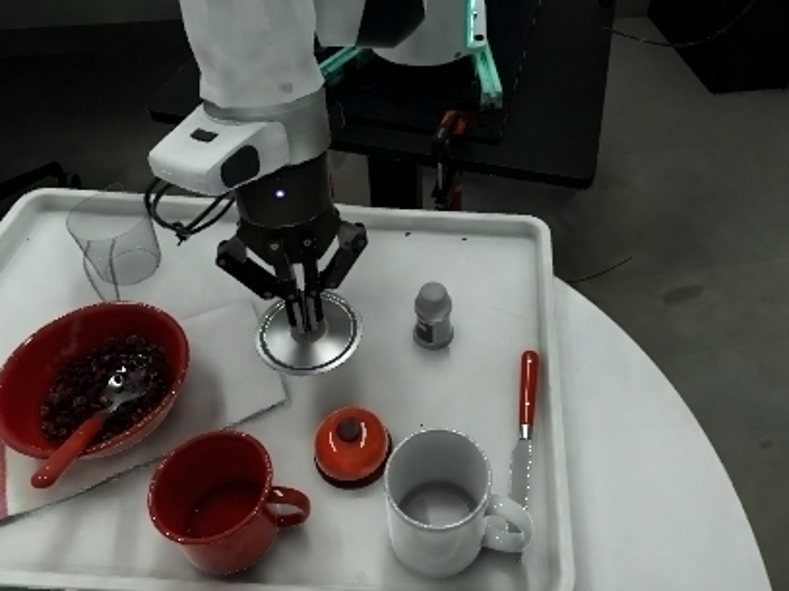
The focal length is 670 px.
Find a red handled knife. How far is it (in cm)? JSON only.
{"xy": [524, 452], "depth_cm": 62.0}
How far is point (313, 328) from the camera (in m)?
0.603
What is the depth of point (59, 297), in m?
0.737
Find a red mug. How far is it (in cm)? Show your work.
Location: (190, 498)
Edge pixels: (176, 449), (266, 552)
Apparent size = √((266 − 176)² + (552 − 449)²) = 137 px
Actual size ≈ 11.0 cm
Distance = focal length × actual size / apparent size = 670 × 11.0 / 137 = 53.8 cm
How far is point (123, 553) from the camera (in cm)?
55.0
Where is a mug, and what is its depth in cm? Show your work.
Location: (442, 471)
Edge pixels: (426, 428), (472, 561)
Apparent size = √((472 − 426)² + (561 − 428)²) = 141 px
Actual size ≈ 11.6 cm
Distance = focal length × actual size / apparent size = 670 × 11.6 / 141 = 55.1 cm
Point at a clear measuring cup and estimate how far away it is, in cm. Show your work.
Location: (117, 217)
Edge pixels: (97, 193), (134, 284)
Apparent size = √((134 − 97)² + (284 − 193)²) = 98 px
Actual size ≈ 10.8 cm
Distance = focal length × actual size / apparent size = 670 × 10.8 / 98 = 73.8 cm
